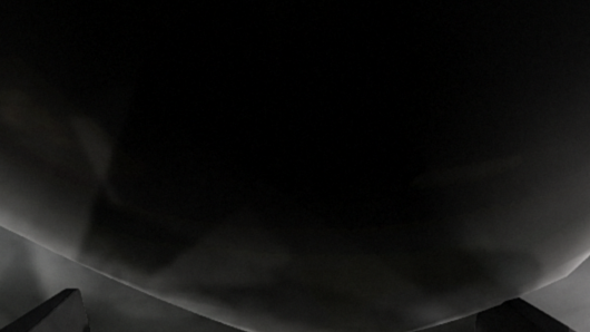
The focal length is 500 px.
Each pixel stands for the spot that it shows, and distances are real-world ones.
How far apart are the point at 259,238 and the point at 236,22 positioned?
0.035m

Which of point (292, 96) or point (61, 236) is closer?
point (292, 96)

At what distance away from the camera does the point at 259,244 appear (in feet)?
0.244

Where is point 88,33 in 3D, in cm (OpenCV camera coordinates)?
(-2.1, -1.4, 5.0)

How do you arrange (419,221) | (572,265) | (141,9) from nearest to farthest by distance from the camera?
(141,9) → (419,221) → (572,265)

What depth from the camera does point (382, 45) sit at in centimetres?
5.0

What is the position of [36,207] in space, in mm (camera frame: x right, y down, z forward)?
(-39, 6, 74)

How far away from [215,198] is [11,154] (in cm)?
2.8

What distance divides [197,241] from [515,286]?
5.8cm

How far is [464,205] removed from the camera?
0.071 metres

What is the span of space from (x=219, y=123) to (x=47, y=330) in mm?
64

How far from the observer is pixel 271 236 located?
73mm

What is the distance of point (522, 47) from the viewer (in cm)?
5.5

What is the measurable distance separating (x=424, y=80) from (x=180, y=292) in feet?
0.189

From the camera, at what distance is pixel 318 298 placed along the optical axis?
87mm

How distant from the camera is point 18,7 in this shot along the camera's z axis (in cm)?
4.9

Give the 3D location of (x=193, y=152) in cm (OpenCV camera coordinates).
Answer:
(-1.2, -0.2, 6.0)

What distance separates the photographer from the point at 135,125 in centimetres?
5.8

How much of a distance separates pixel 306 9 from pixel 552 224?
0.183ft

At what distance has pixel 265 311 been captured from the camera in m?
0.091

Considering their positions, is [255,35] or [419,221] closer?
[255,35]

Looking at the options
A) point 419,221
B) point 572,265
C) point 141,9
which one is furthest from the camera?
point 572,265

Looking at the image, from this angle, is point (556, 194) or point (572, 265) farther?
point (572, 265)
